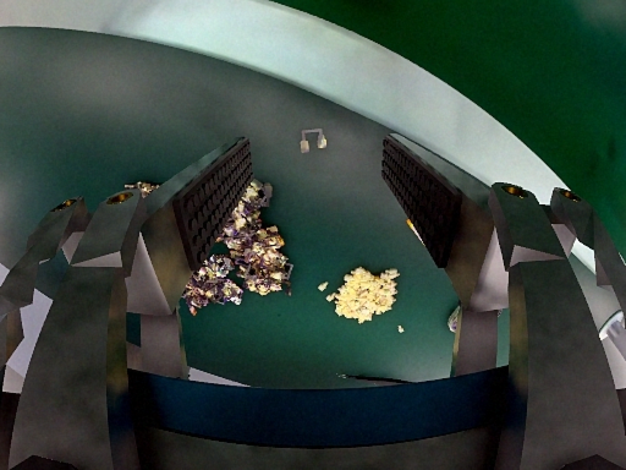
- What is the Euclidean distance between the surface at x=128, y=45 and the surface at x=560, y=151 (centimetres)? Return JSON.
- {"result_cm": 33.0}
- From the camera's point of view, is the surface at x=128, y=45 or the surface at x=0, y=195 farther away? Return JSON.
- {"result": "surface at x=0, y=195"}
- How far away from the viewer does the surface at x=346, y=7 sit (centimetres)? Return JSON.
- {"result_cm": 13.1}
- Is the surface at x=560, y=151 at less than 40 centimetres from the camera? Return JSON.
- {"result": true}
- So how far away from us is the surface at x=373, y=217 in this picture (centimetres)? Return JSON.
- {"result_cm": 18.1}
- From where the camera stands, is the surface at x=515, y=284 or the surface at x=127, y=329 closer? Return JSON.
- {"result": "surface at x=515, y=284"}
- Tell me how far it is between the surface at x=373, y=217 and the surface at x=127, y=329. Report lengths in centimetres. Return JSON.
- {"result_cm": 27.1}
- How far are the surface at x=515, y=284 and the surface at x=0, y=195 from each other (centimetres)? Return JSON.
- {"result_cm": 38.2}
